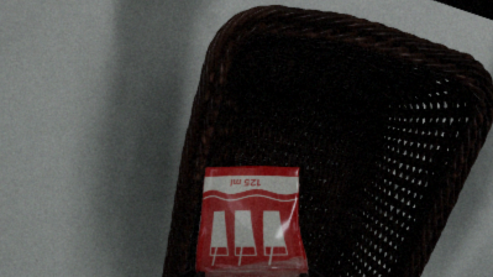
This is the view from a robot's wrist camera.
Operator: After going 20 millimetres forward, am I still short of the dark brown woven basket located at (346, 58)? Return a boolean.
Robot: true
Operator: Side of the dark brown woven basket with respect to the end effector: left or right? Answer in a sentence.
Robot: For alignment with the dark brown woven basket, the direction of travel is right.
